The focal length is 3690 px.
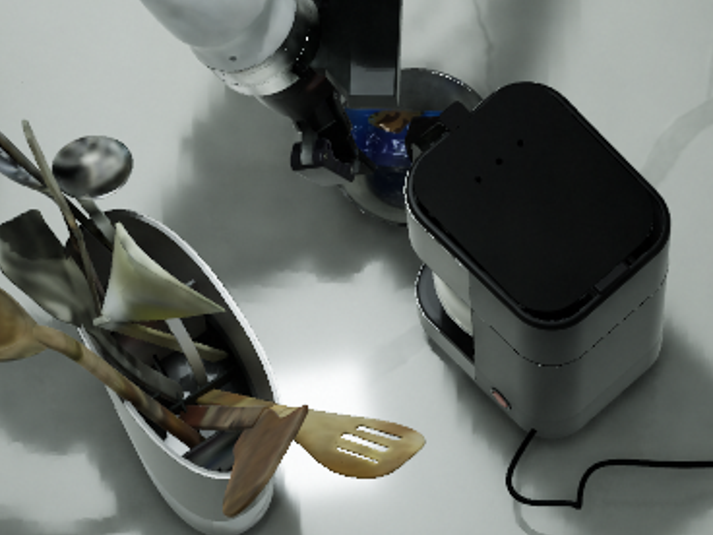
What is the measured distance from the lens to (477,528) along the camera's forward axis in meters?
2.781

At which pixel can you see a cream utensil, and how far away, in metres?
[121,307], 2.699 metres

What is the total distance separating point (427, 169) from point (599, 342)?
0.180 m

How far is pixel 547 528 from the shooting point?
277.9 centimetres

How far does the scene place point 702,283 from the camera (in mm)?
2841

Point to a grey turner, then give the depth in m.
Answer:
(31, 247), 2.703 m

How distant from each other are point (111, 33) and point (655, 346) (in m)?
0.509

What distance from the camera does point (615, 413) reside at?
2.808m

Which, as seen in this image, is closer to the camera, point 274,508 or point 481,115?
point 481,115

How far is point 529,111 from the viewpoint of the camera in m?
2.621

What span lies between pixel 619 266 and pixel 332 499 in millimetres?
342

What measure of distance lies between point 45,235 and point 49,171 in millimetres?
93

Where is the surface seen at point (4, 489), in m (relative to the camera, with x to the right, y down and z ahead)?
(-0.267, 0.169, 2.807)

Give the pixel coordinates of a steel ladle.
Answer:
(93, 156)

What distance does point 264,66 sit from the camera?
8.641 feet

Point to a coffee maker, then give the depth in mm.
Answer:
[601, 305], 2581 mm

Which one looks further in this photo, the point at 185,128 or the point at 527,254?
the point at 185,128

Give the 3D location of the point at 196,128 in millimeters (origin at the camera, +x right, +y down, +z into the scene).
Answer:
(-126, -109, 2904)

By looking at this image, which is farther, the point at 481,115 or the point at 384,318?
the point at 384,318

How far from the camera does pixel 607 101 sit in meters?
2.897

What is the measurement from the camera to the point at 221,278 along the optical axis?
2.859 m
